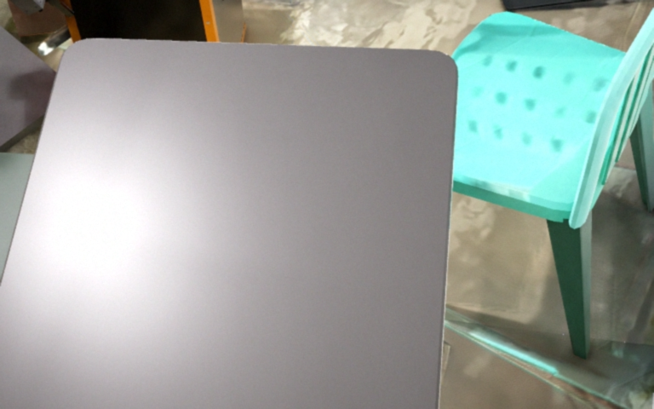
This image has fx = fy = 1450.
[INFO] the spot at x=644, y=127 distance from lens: 2.68 m.
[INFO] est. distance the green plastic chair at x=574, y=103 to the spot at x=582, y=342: 0.46 m.
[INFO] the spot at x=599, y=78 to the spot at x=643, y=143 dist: 0.20 m.
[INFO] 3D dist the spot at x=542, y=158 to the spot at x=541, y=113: 0.10 m.
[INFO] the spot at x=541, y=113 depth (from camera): 2.55 m.
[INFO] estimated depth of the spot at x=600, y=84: 2.57 m.
